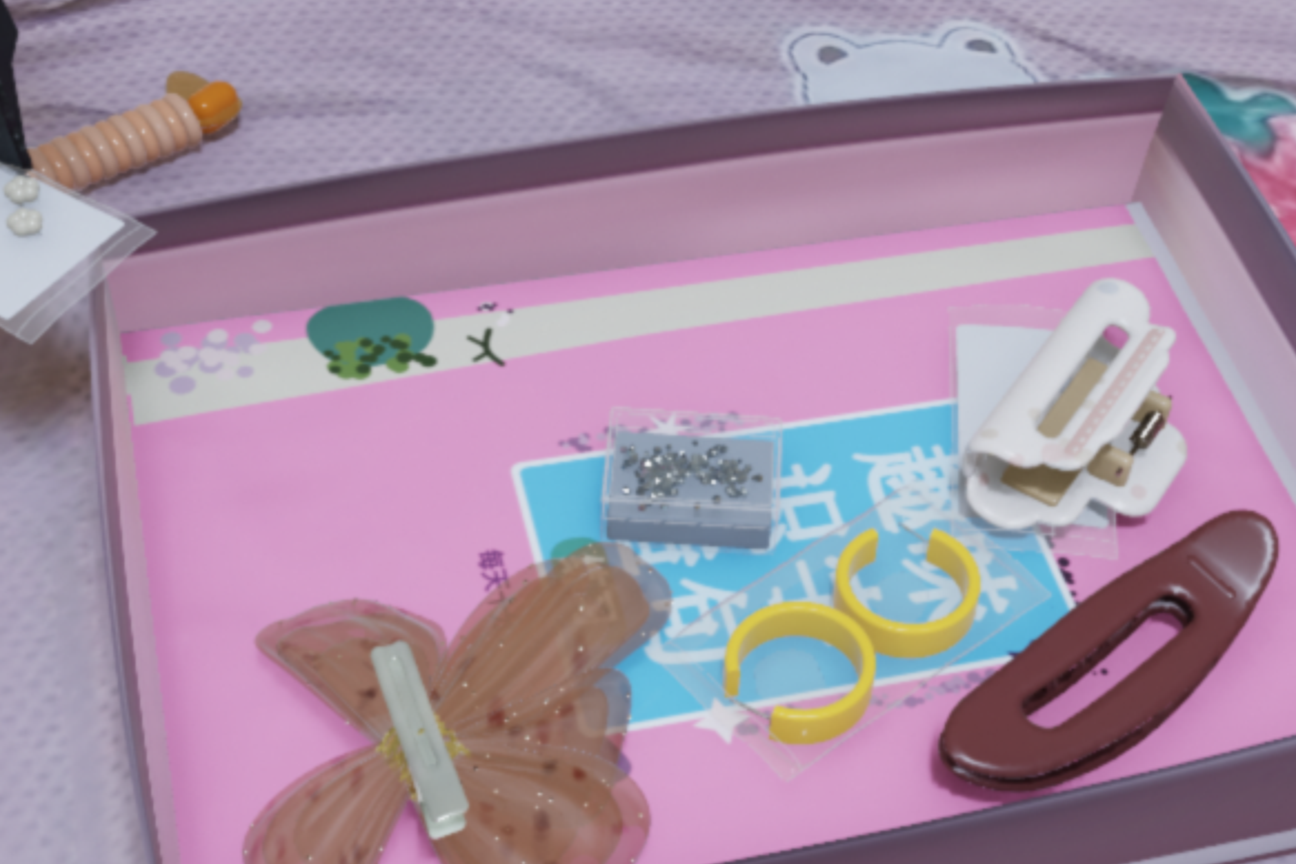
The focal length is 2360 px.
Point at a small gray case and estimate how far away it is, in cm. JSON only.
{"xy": [703, 469], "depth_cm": 60.5}
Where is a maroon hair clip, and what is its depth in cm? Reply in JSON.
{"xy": [1014, 758], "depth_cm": 54.9}
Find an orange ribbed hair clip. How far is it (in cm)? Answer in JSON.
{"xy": [107, 141], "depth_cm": 68.0}
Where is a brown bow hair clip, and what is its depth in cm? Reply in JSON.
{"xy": [514, 822], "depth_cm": 52.8}
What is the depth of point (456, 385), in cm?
64.5
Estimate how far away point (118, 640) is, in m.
0.53
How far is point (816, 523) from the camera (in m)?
0.62
